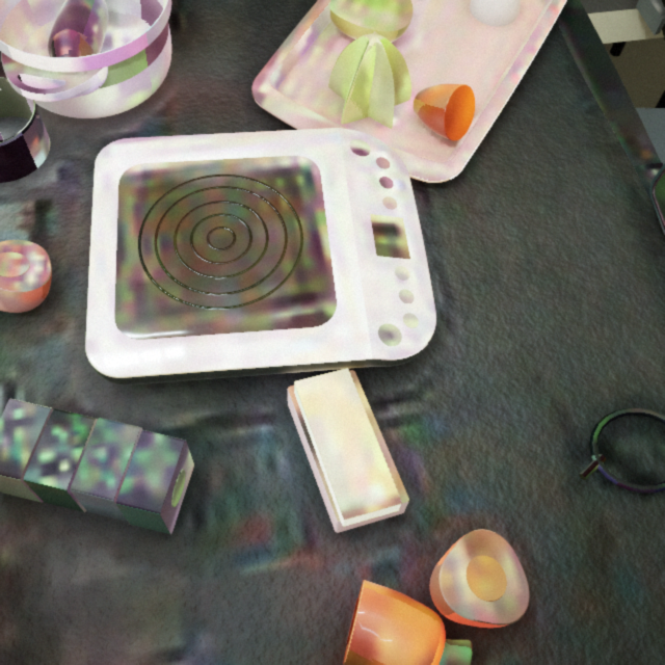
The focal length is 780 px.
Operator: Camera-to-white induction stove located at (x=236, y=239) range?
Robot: roughly 42.4 cm
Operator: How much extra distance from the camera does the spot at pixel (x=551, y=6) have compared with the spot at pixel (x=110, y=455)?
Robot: roughly 19.4 cm
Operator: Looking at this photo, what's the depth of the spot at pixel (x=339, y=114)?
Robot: roughly 51.3 cm
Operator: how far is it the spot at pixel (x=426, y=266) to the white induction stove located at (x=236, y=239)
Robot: roughly 10.6 cm
